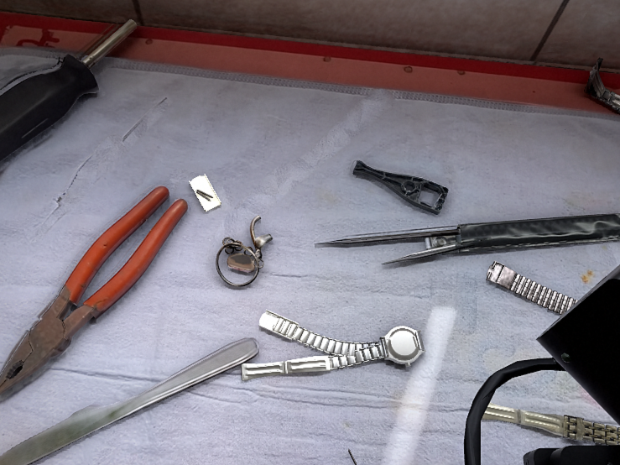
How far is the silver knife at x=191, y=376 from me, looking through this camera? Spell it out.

forty-two centimetres

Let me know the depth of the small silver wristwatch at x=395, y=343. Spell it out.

forty-three centimetres

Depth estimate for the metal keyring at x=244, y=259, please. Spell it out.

forty-five centimetres

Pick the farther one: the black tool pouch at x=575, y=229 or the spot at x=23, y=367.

the black tool pouch at x=575, y=229

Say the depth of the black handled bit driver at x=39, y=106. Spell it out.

forty-seven centimetres

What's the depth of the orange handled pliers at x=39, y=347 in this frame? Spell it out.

forty-one centimetres

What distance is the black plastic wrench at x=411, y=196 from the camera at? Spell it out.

forty-eight centimetres

